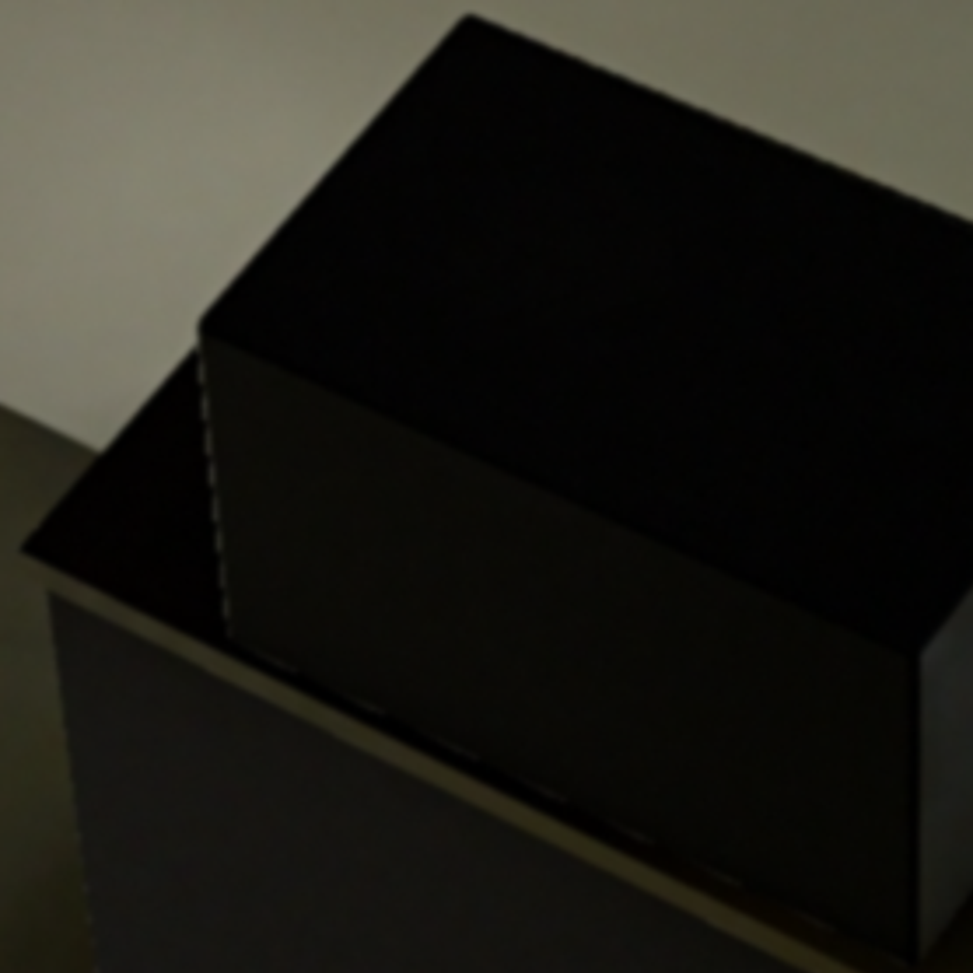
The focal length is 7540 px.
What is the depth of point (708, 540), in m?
4.18
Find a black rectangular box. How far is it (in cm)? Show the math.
Location: (719, 621)
Endpoints: (521, 780), (794, 154)
Apparent size = sqrt((794 - 521)^2 + (780 - 154)^2) = 683 px
Real size: about 40.1 cm
Distance = focal length * real size / apparent size = 7540 * 40.1 / 683 = 442.7 cm
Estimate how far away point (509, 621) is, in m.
4.33
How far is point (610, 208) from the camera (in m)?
4.34
